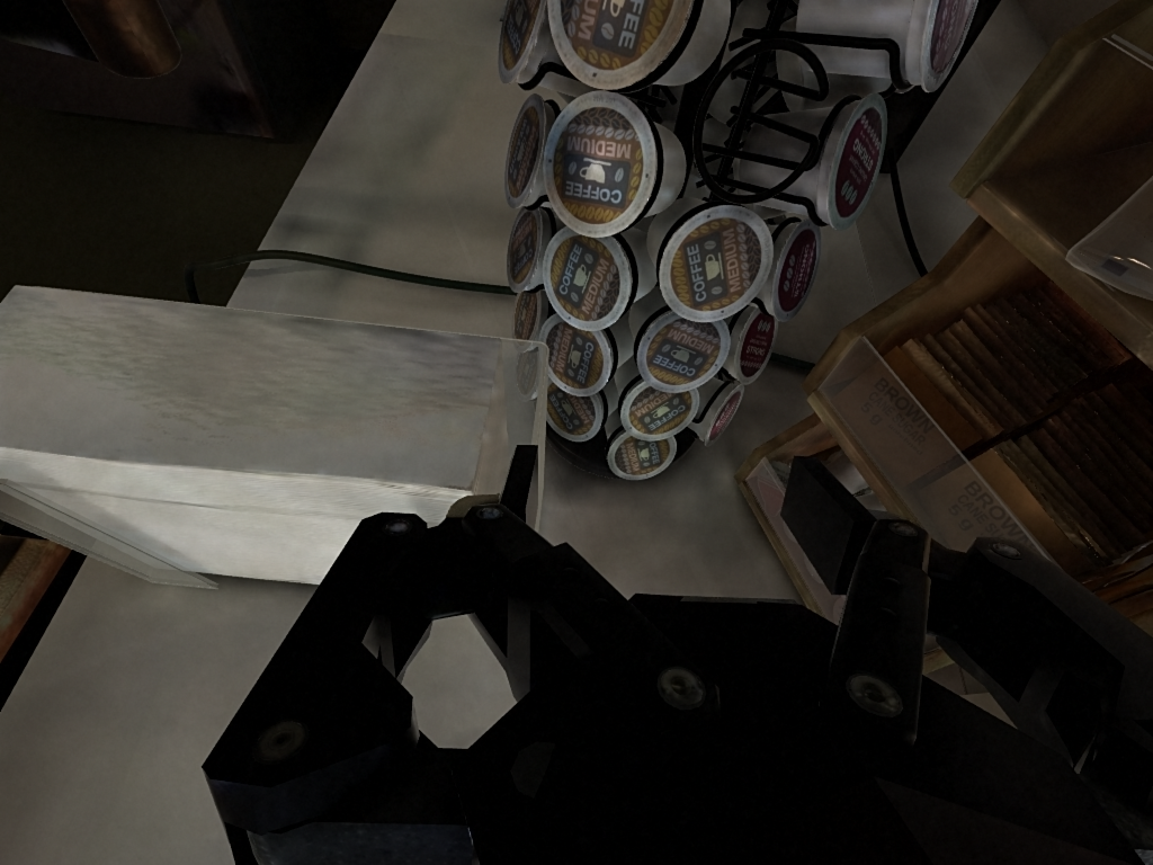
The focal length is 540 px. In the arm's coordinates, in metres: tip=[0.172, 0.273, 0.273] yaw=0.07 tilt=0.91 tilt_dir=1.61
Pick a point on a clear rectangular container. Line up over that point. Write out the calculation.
Clear rectangular container: pixel (78, 532)
Spot straight below the gripper: (588, 613)
Offset right in the picture ~ -0.268 m
Offset up in the picture ~ 0.007 m
Picture right, in the arm's axes = (cos(yaw), sin(yaw)) = (cos(0.07), sin(0.07)) = (0.998, 0.070)
Picture up, in the arm's axes = (-sin(yaw), cos(yaw)) = (-0.070, 0.998)
Move = offset right * picture right + offset up * picture up = -0.268 * (0.998, 0.070) + 0.007 * (-0.070, 0.998) = (-0.268, -0.012) m
Goal = tip + move = (0.172, 0.273) + (-0.268, -0.012) = (-0.096, 0.261) m
Distance to move = sqrt((-0.268)**2 + (-0.012)**2) = 0.268 m
Lined up to begin with (within 0.02 m)? 0.268 >= 0.02, so no
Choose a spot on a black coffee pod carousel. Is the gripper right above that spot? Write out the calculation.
Black coffee pod carousel: pixel (696, 105)
Spot straight below the gripper: (588, 613)
Offset right in the picture ~ 0.022 m
Offset up in the picture ~ 0.170 m
Picture right, in the arm's axes = (cos(yaw), sin(yaw)) = (cos(0.07), sin(0.07)) = (0.998, 0.070)
Picture up, in the arm's axes = (-sin(yaw), cos(yaw)) = (-0.070, 0.998)
Move = offset right * picture right + offset up * picture up = 0.022 * (0.998, 0.070) + 0.170 * (-0.070, 0.998) = (0.010, 0.171) m
Goal = tip + move = (0.172, 0.273) + (0.010, 0.171) = (0.182, 0.444) m
Distance to move = sqrt(0.010**2 + 0.171**2) = 0.171 m
Lined up (within 0.02 m)? 0.171 >= 0.02, so no
